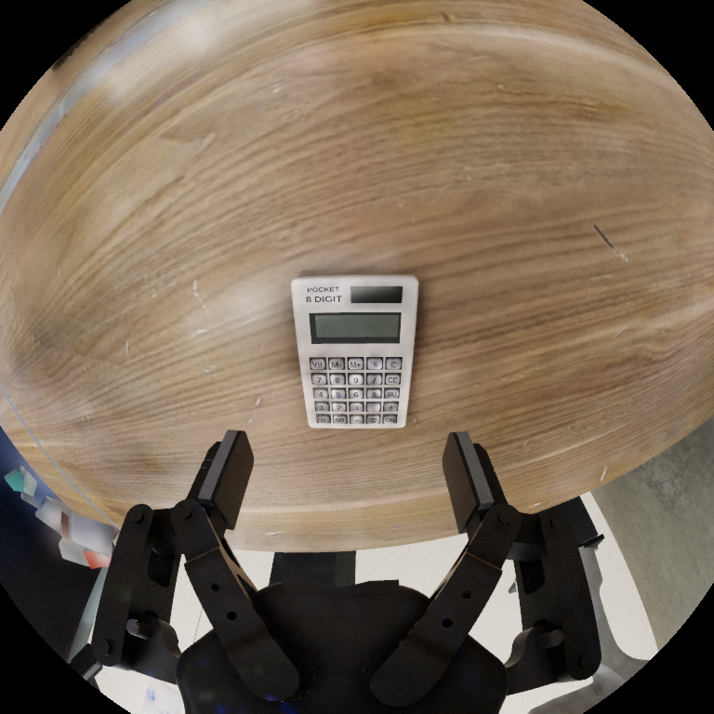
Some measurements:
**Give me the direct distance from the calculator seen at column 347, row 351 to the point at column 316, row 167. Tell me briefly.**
Around 8.4 cm.

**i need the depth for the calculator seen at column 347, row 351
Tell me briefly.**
I'd estimate 13.6 cm.

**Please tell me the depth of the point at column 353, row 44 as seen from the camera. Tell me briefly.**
7.1 cm, roughly.

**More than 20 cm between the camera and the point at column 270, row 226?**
no

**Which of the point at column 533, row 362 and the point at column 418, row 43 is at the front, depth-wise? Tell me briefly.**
The point at column 418, row 43 is nearer the lens.

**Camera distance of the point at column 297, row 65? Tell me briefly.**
The camera is 7.7 cm from the point at column 297, row 65.

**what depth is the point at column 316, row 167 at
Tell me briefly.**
Roughly 10.2 cm.

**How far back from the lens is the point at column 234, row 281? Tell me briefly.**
It's roughly 12.8 cm from the lens.

